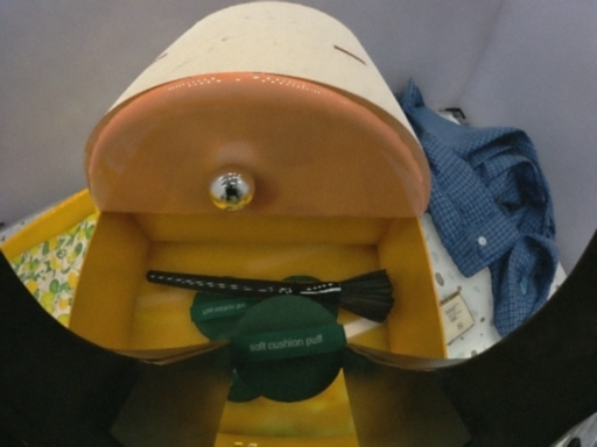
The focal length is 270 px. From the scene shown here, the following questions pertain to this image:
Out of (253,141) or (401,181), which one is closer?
(253,141)

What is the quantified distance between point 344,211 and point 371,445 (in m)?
0.11

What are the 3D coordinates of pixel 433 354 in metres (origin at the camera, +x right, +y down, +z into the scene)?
(0.074, 0.072, 0.122)

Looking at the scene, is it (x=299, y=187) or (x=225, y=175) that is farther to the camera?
(x=299, y=187)

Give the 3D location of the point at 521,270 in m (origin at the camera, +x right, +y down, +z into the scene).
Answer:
(0.322, 0.068, 0.285)

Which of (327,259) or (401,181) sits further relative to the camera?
(327,259)

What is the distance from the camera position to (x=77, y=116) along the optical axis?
280mm

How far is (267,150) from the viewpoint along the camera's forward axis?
0.11 meters

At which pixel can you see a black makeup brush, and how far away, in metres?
(364, 288), 0.179 metres

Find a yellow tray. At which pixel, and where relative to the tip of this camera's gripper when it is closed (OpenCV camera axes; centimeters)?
(60,220), offset (-34.9, -5.4, 17.2)

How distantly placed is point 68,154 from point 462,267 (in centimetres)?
63.1

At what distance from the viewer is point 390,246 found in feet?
0.65

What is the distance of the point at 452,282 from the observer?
0.31 m

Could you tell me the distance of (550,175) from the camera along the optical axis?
0.35m

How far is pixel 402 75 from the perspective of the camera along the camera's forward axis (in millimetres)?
433

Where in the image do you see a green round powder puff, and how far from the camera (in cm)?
[288,367], 10.6 cm

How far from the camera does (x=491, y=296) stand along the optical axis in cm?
30.1

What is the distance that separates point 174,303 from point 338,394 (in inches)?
5.66

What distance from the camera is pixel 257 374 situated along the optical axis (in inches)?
4.09

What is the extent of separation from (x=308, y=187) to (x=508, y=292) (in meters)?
0.32
